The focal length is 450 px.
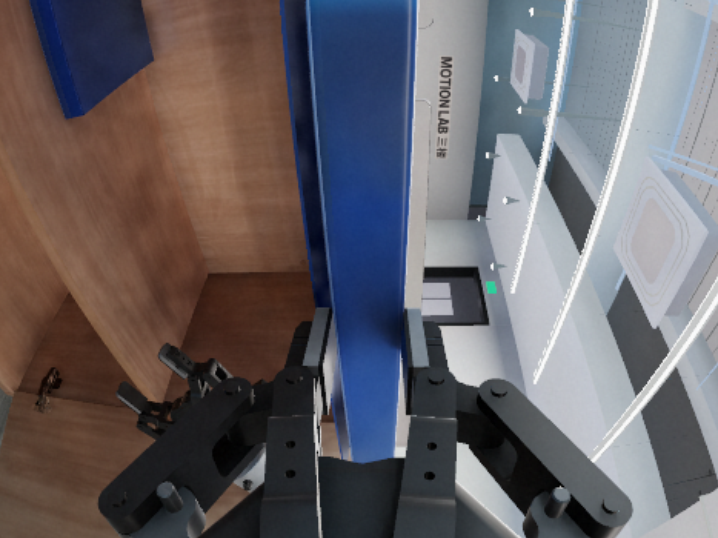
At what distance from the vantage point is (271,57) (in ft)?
2.305

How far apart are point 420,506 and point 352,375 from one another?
0.359 ft

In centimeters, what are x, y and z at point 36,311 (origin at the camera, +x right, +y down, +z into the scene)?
(-81.1, 9.6, 91.0)

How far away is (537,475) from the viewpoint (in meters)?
0.099

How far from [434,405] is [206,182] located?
2.841 ft

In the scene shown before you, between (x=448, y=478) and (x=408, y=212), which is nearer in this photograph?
(x=448, y=478)

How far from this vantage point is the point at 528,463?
102 mm

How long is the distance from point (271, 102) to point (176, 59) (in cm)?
19.8

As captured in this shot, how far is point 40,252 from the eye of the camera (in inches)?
36.75

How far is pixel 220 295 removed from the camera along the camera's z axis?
100.4 cm

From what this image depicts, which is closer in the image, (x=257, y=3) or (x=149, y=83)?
(x=257, y=3)

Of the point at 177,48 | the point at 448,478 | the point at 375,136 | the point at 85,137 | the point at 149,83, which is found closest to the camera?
the point at 448,478

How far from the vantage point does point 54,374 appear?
835 mm

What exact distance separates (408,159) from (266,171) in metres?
0.788

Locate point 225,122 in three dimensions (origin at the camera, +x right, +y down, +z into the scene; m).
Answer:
(-0.255, -0.279, 0.790)

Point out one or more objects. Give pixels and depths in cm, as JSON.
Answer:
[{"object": "blue folder", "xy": [335, 79], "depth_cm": 10.5}]

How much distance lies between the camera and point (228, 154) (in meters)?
0.838

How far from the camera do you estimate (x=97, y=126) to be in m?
0.589
